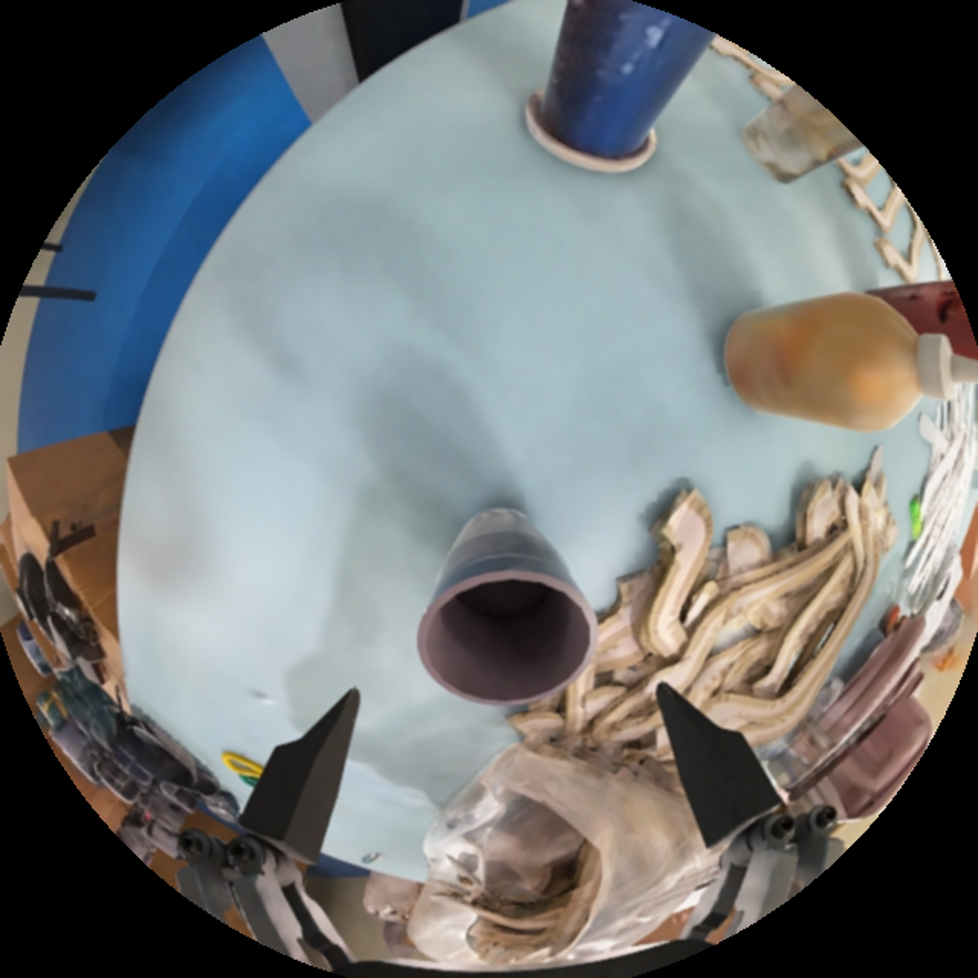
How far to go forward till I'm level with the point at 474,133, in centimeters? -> 11.0 centimeters
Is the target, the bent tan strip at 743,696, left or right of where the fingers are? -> right
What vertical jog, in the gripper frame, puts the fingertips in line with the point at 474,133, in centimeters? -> 26.6 centimeters up
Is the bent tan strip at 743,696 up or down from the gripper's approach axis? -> down
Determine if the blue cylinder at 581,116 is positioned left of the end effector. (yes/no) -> no
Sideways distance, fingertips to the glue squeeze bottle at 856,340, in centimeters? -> 14.3 centimeters to the right
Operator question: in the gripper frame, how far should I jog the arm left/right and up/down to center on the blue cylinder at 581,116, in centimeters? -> 4.3 centimeters to the right, then 25.3 centimeters up
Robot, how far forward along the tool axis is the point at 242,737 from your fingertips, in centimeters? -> 10.5 centimeters
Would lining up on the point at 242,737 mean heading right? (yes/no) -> no
